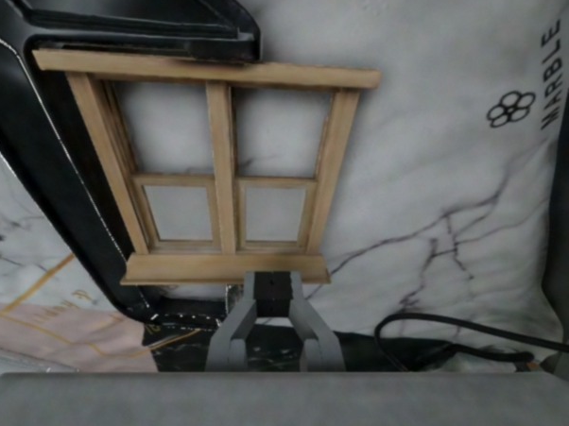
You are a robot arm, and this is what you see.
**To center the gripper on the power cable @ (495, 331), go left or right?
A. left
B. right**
B

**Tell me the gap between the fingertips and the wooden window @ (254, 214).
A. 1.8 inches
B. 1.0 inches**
A

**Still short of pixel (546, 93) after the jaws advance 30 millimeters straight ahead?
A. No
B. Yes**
B

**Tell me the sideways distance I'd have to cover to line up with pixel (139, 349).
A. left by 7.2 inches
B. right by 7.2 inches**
A

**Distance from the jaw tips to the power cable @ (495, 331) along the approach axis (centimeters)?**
1.5 centimeters.

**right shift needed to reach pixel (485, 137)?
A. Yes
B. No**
A

